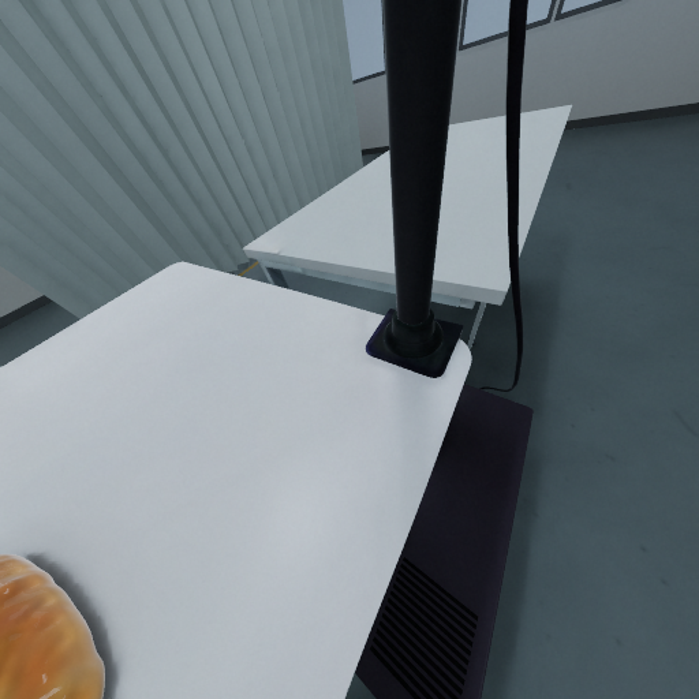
which nearer the black stand located at column 410, row 352 vs pixel column 171, row 387 ... black stand located at column 410, row 352
which nearer pixel column 526, row 357 vs pixel column 45, row 654 ... pixel column 45, row 654
which nearer pixel column 519, row 0 vs pixel column 18, row 672 ... pixel column 519, row 0
which nearer pixel column 471, row 376 vs pixel column 651, row 687 ... pixel column 651, row 687
point-to-point distance the black stand located at column 410, row 352–pixel column 651, row 687 (centimeters) ... 101
pixel column 471, row 376 ↔ pixel column 519, row 0 distance (centimeters) ... 111
measured distance pixel column 45, row 654 to pixel column 171, row 387 (centimeters) ... 18
